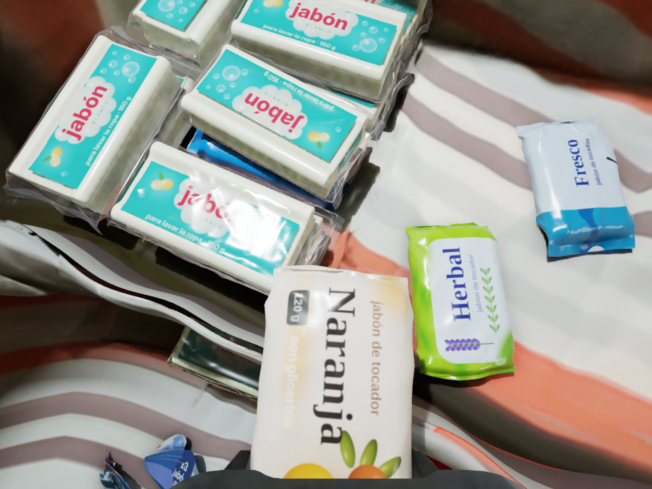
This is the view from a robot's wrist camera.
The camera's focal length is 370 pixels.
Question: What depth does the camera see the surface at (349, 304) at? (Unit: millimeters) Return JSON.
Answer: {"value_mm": 135}

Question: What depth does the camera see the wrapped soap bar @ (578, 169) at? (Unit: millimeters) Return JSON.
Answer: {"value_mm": 260}

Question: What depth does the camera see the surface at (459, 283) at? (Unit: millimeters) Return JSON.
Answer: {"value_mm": 240}

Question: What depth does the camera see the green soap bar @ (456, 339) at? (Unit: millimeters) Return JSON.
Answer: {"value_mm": 231}

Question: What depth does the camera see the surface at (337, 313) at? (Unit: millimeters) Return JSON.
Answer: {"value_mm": 134}

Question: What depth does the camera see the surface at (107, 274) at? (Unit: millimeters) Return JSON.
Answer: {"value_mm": 220}

